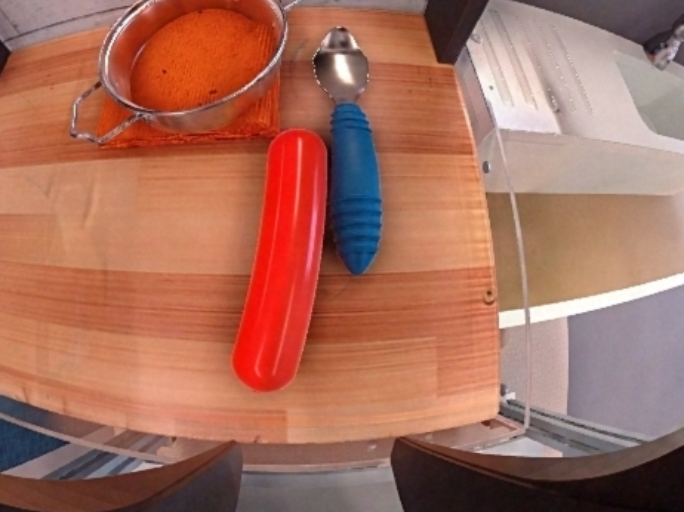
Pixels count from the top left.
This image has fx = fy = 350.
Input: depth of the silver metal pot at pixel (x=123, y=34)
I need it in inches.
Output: 6.4 inches.
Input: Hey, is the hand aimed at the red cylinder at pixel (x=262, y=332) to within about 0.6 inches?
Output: No.
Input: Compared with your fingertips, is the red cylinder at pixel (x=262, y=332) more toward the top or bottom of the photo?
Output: Top.
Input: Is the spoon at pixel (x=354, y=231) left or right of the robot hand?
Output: Right.
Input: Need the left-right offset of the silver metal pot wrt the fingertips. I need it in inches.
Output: Left by 4.0 inches.
